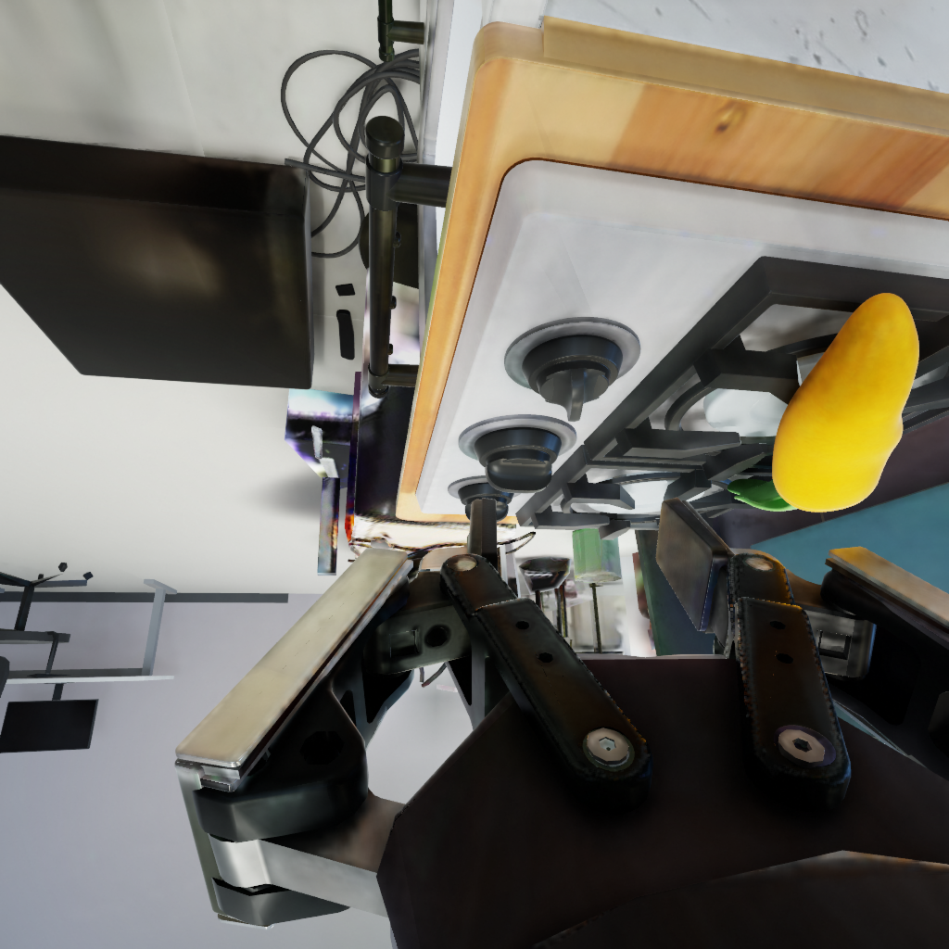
**Question:** Calculate the tool-frame translation, excluding approach, that aligns the gripper with the stove knob at (556, 365).
**Answer:** left 0.3 centimetres / up 4.2 centimetres

**Question:** In which lateral direction, left or right, does the orange carrot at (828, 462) sit relative to the gripper?
**Answer:** right

**Question:** Could you tell me the side and height adjustment to line the gripper up with the surface at (684, 624)?
**Answer:** right 13.8 centimetres / down 19.9 centimetres

**Question:** In the gripper frame, how far must I translate up or down so I'm aligned with the orange carrot?
**Answer:** up 1.2 centimetres

**Question:** how far left right up down to get on the surface at (689, 168)
**Answer:** right 2.5 centimetres / up 9.9 centimetres

**Question:** I need the distance between the fingertips and the surface at (457, 467).
**Answer:** 15.2 centimetres

